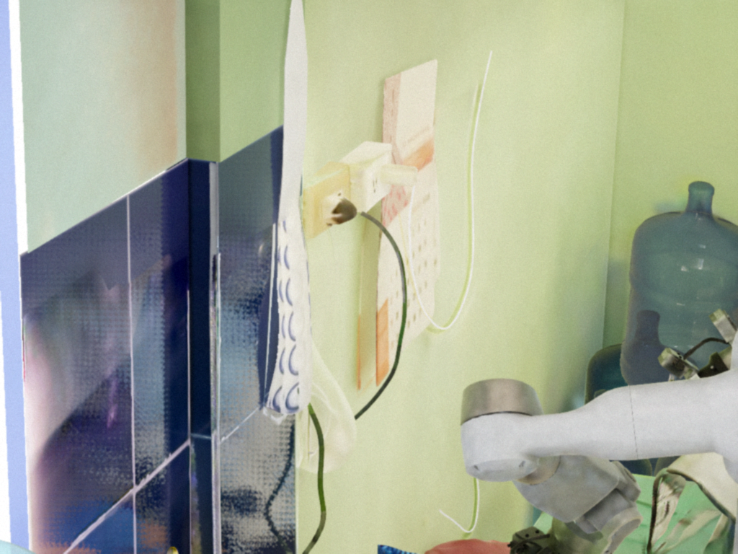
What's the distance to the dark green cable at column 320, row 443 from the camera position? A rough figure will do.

That's 2.4 m.

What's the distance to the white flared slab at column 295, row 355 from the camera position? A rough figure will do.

That's 2.3 m.

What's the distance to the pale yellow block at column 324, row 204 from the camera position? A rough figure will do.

That's 2.5 m.

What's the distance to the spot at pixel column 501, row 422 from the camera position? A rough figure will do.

That's 2.3 m.

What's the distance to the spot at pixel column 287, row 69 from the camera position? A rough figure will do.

That's 2.2 m.

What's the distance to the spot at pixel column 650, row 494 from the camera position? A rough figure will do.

That's 3.8 m.

